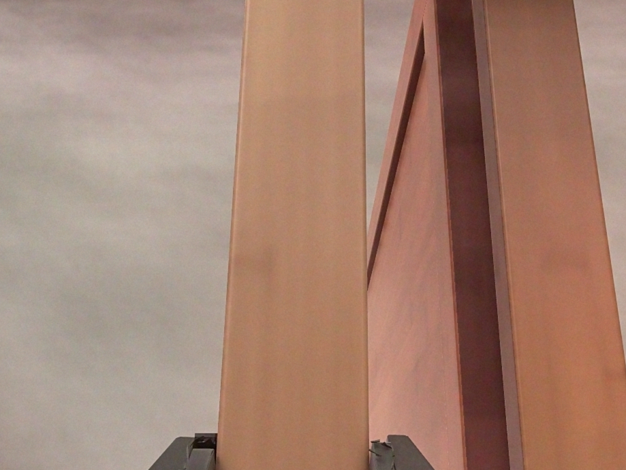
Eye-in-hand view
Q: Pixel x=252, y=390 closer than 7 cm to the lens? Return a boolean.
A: false
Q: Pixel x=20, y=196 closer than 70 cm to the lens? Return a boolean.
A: true
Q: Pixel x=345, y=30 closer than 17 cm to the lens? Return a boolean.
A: true
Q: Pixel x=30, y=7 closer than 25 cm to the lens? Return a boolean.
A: false
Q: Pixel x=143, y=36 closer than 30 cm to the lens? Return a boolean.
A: false
